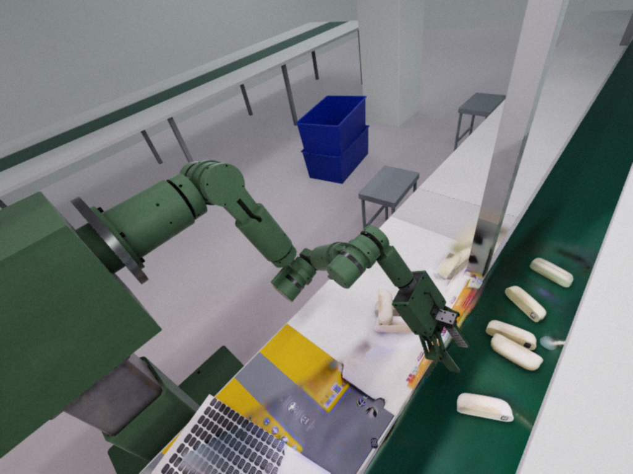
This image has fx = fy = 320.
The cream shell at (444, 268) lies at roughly 995 millimetres from the camera.
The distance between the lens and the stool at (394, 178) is 1949 millimetres.
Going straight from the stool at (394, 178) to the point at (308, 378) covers 1426 millimetres.
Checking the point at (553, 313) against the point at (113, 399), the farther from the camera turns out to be the point at (553, 313).
